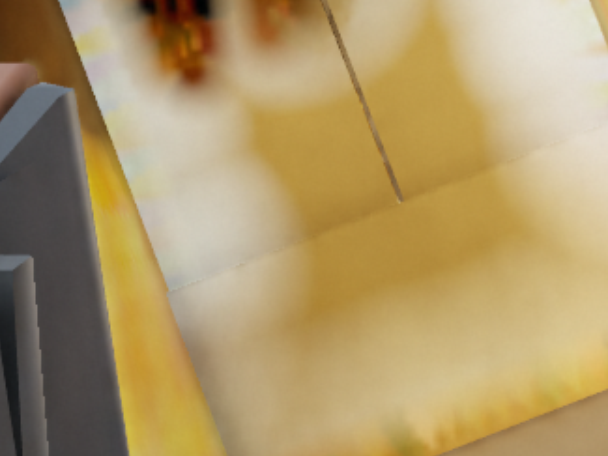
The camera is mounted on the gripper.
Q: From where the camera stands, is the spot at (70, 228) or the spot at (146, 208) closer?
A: spot at (70, 228)
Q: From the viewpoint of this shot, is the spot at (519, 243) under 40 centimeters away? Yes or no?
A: yes
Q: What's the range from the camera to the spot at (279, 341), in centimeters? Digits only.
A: 23.5
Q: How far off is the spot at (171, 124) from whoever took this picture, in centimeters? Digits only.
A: 24.2
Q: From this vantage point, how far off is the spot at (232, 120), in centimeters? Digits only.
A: 24.0
